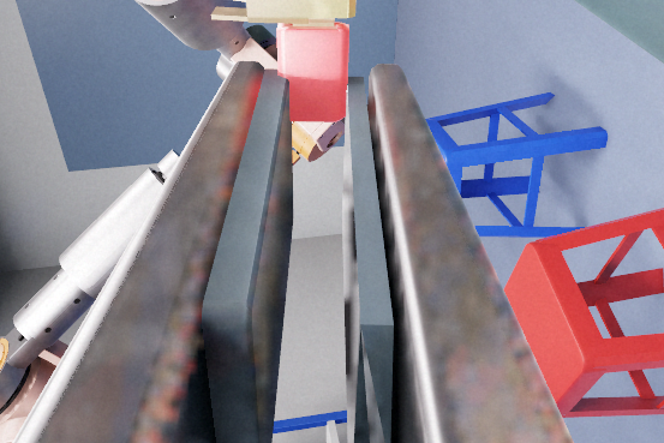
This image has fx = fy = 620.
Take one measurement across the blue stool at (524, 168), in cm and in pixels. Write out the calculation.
Real size: about 43.7 cm
Opposite edges: (510, 100), (540, 237)
Apparent size = sqrt((540 - 510)^2 + (237 - 100)^2) = 140 px
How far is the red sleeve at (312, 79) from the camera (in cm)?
7.1
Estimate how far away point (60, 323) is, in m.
0.541
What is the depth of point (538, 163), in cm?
172.6
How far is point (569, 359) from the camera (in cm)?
112.2
